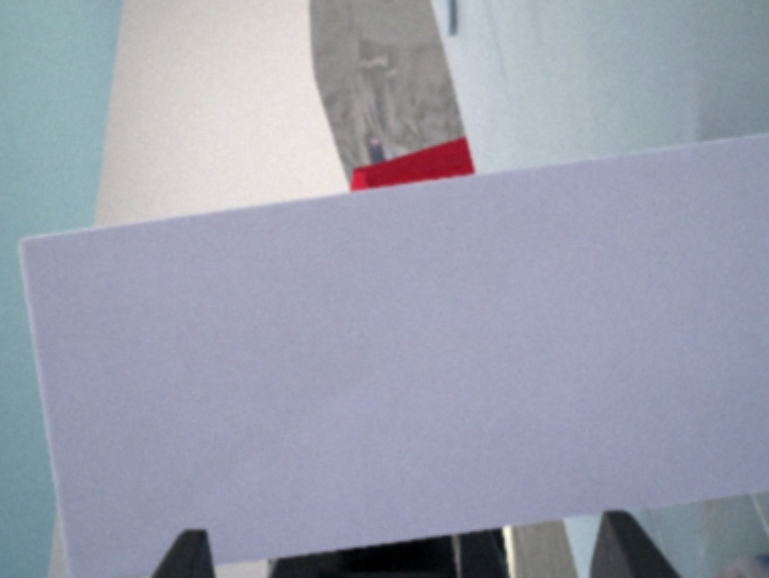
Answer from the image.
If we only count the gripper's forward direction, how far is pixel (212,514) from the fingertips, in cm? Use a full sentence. The along-axis distance from the fingertips to pixel (212,514) works out to 3.8 centimeters.
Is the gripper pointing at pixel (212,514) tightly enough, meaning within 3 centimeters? no
